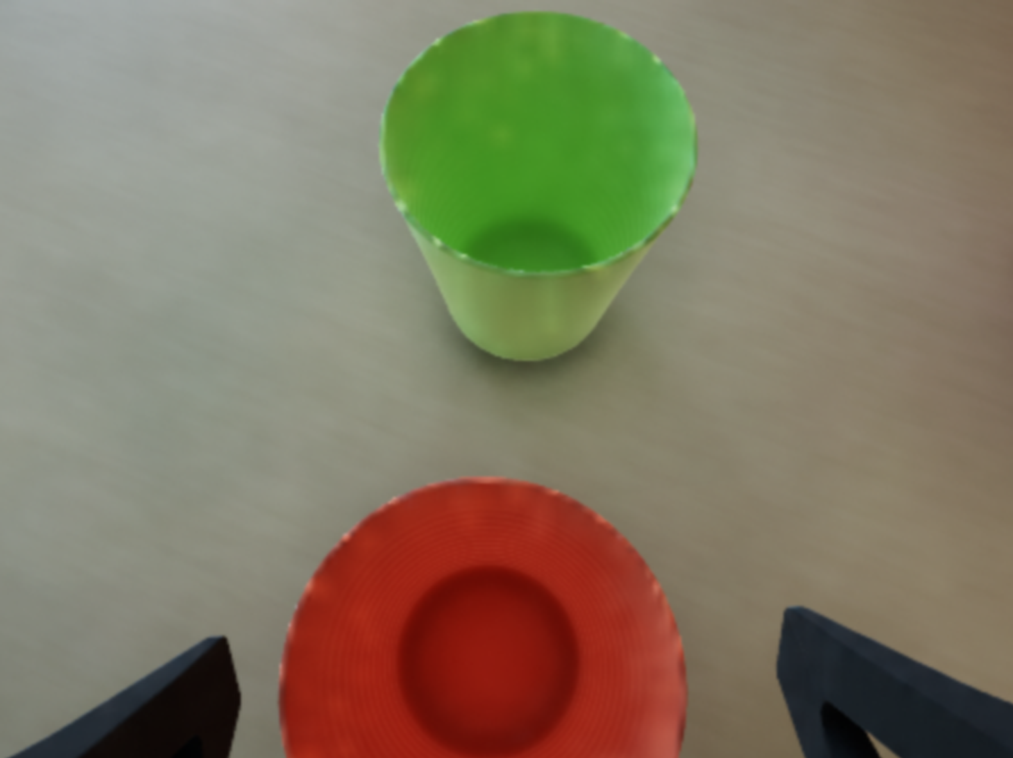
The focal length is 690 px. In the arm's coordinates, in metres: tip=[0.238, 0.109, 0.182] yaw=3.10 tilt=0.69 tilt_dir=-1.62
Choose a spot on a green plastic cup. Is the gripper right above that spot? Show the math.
Green plastic cup: pixel (509, 116)
Going straight down, the gripper lands at: (503, 639)
Offset right in the image ≈ 0.010 m
Offset up in the image ≈ 0.150 m
Image right, in the arm's axes = (cos(yaw), sin(yaw)) = (cos(3.10), sin(3.10)) = (-0.999, 0.042)
Image up, in the arm's axes = (-sin(yaw), cos(yaw)) = (-0.042, -0.999)
Move = offset right × image right + offset up × image up = 0.010 × (-0.999, 0.042) + 0.150 × (-0.042, -0.999) = (-0.016, -0.149) m
Target = tip + move = (0.238, 0.109) + (-0.016, -0.149) = (0.222, -0.040) m
Distance to move = √((-0.016)² + (-0.149)²) = 0.150 m
Lined up (within 0.02 m)? 0.150 ≥ 0.02, so no
